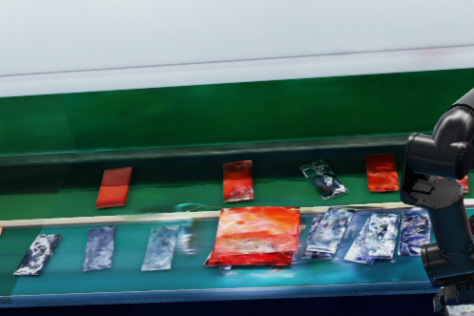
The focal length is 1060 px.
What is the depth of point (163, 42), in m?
2.688
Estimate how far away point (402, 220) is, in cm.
284.8
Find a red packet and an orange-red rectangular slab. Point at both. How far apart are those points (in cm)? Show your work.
Red packet: at (238, 185), depth ≈ 306.1 cm
Orange-red rectangular slab: at (254, 232), depth ≈ 286.1 cm
Gap across the image ≈ 14.5 cm
Depth gap = 306.1 - 286.1 = 20.0 cm
Total distance = sqrt(gap across the image^2 + depth gap^2) = sqrt(14.5^2 + 20.0^2) = 24.7 cm
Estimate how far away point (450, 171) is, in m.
2.025
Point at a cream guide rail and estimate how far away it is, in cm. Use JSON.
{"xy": [171, 216], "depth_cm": 299.5}
